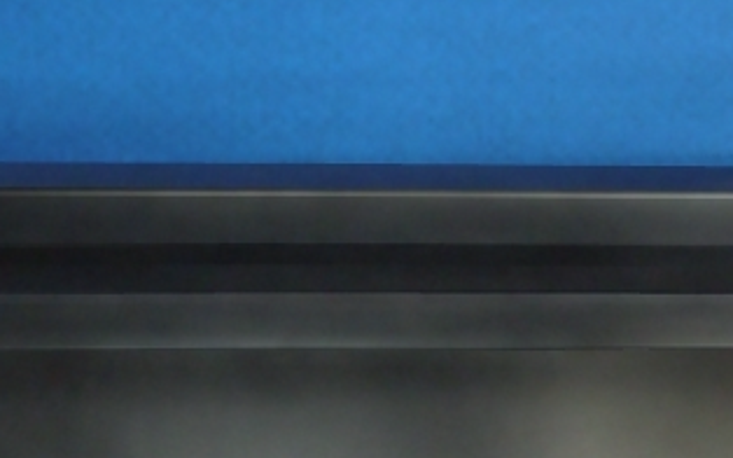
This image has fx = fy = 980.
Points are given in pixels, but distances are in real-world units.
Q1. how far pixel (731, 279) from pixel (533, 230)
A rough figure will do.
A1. 1 in.

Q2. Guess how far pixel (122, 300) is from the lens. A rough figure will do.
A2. 4 in.

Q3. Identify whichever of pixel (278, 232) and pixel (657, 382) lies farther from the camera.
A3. Pixel (657, 382).

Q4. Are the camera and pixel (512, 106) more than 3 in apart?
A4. Yes.

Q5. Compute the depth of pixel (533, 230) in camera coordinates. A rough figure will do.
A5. 4 in.

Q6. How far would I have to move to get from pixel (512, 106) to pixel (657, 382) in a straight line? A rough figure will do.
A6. 2 in.

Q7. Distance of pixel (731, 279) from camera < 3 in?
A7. No.

